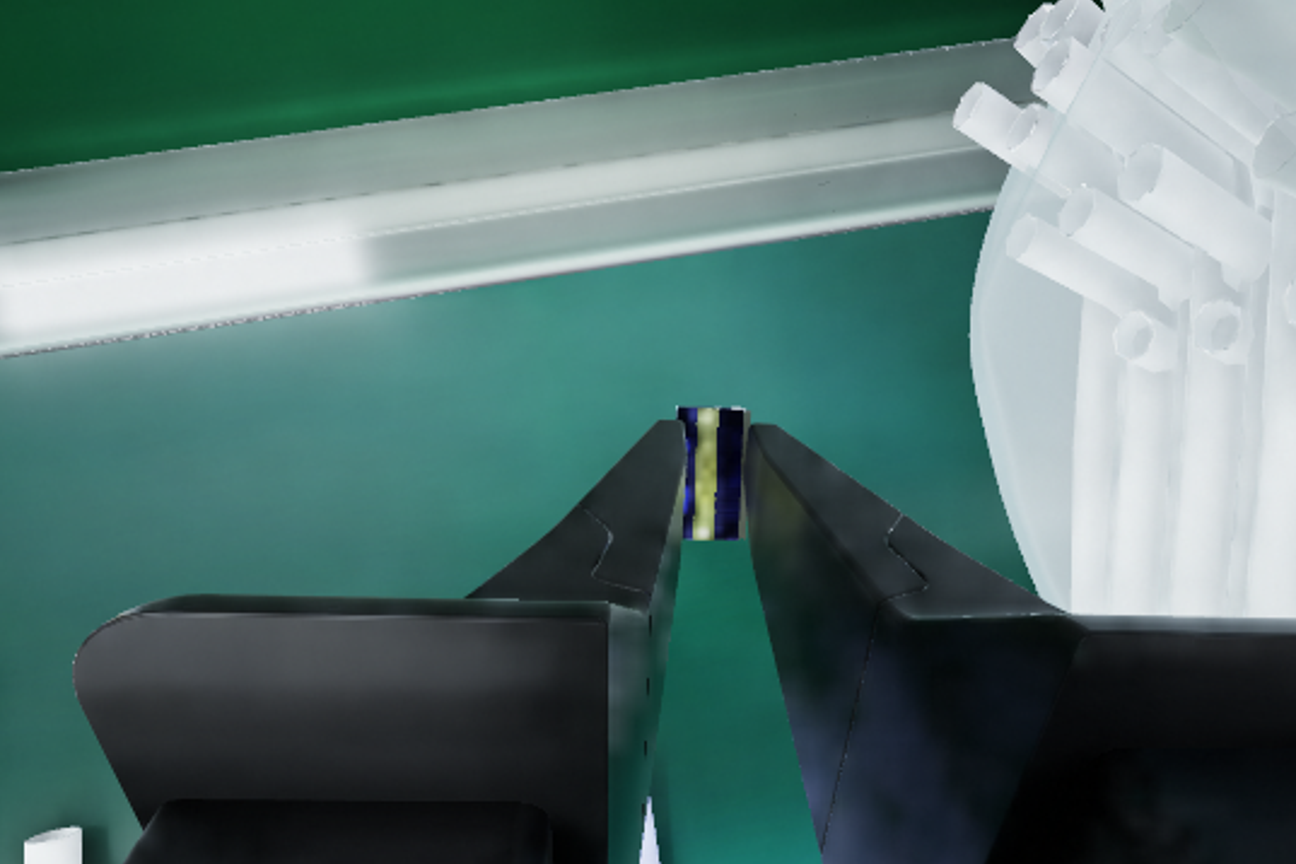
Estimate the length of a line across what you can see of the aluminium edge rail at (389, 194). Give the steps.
Physical span ≈ 4.8 cm
Endpoints: (380, 123), (403, 299)
Span in the image = √((403 − 380)² + (299 − 123)²) = 177 px
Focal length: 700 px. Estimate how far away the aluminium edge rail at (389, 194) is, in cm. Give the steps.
Depth = focal length × physical span ÷ span in the image = 700 × 4.8 ÷ 177 = 19.0 cm
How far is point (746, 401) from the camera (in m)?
0.191
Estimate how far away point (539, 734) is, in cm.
4.0
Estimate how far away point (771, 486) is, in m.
0.092
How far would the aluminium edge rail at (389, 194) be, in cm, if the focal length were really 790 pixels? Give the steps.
Depth = focal length × physical span ÷ span in the image = 790 × 4.8 ÷ 177 = 21.4 cm
